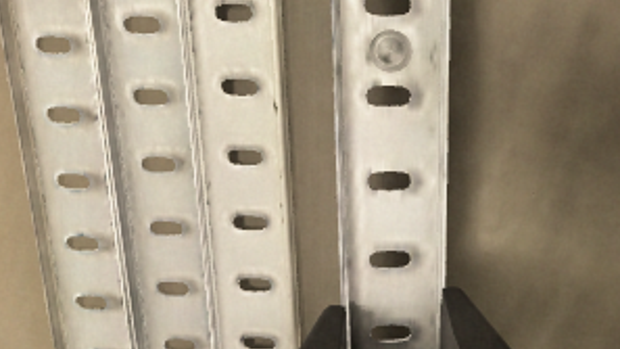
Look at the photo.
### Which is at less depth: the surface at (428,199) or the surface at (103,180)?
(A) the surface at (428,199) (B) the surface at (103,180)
(A)

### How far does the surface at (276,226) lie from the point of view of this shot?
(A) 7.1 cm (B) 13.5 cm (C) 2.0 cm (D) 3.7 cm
(B)

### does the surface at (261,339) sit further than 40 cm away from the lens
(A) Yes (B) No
(B)

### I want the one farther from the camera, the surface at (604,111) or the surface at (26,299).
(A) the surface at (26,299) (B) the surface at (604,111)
(A)

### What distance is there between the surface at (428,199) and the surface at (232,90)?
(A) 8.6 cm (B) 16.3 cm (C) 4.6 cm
(C)

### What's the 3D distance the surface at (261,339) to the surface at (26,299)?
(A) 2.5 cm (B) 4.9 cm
(B)

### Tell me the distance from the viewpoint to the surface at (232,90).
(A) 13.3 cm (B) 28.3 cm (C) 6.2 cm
(A)

